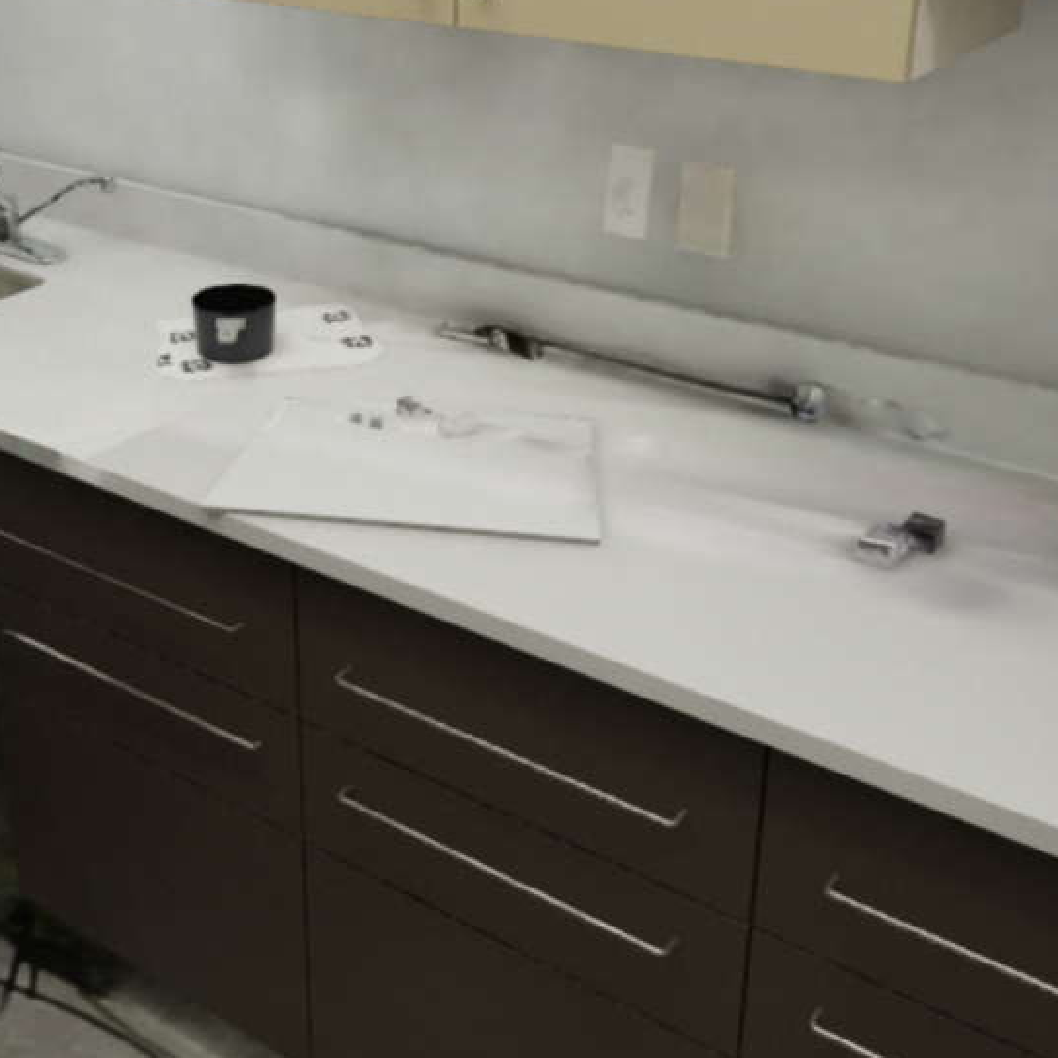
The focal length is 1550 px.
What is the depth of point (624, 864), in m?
1.503
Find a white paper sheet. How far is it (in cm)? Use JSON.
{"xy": [308, 326], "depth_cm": 220.0}
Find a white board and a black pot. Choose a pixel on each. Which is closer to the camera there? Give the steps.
White board: at (468, 464), depth ~ 176.8 cm
Black pot: at (236, 320), depth ~ 202.4 cm
Comparison: 176.8 < 202.4
Closer to the camera: white board
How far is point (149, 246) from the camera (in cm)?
254.9
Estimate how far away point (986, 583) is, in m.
1.536
